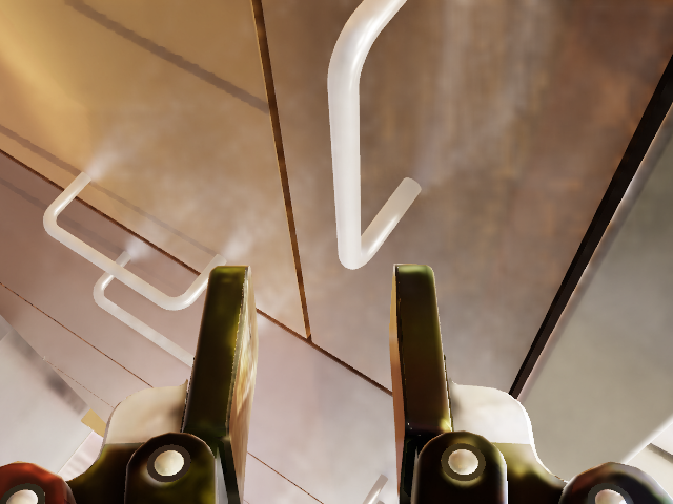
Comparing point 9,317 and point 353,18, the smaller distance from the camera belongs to point 353,18.
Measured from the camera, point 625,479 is 0.11 meters away.
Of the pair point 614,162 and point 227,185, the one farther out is point 227,185.
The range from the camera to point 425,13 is 0.19 meters.
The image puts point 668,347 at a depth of 0.19 meters.
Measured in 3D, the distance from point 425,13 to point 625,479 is 0.12 meters.
